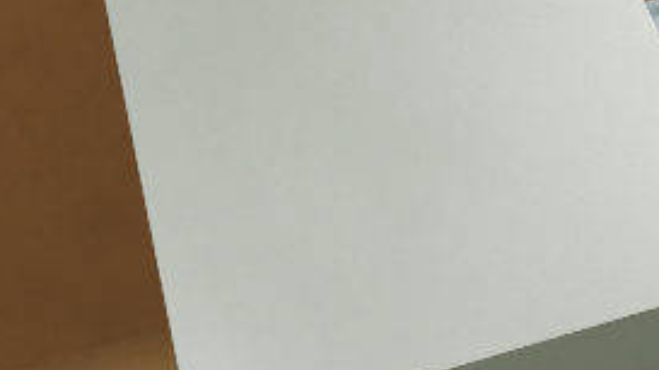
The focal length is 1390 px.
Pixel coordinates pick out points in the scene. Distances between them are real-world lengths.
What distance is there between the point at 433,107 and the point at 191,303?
0.33 m

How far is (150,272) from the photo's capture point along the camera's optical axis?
205.2 centimetres

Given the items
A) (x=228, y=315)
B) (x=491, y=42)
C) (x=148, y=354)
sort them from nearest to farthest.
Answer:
(x=228, y=315) < (x=491, y=42) < (x=148, y=354)

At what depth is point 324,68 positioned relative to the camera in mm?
1512

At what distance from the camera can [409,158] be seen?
1443 millimetres

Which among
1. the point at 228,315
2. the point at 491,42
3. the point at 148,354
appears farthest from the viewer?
the point at 148,354

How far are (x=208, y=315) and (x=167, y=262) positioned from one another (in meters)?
0.08

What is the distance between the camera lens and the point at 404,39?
59.56 inches

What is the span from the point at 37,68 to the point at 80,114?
0.13m

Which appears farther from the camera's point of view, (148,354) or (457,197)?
(148,354)

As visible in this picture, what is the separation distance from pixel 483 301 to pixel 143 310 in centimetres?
79.4

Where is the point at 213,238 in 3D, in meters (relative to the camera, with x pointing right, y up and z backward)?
(-0.119, -0.055, -1.437)

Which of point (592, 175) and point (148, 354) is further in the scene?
point (148, 354)

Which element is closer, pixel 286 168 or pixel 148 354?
pixel 286 168

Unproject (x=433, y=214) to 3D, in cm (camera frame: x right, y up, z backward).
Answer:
(10.5, -2.9, -140.8)

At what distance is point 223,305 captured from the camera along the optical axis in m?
1.40

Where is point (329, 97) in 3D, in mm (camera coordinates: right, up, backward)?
(0, 93, -1494)

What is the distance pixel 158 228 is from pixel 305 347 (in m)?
0.21

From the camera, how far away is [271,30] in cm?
154.8

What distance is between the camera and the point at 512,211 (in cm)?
139.4

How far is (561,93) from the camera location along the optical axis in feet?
4.75

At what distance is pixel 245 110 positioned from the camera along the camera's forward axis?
150.4cm

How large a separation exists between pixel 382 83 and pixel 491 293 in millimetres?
272
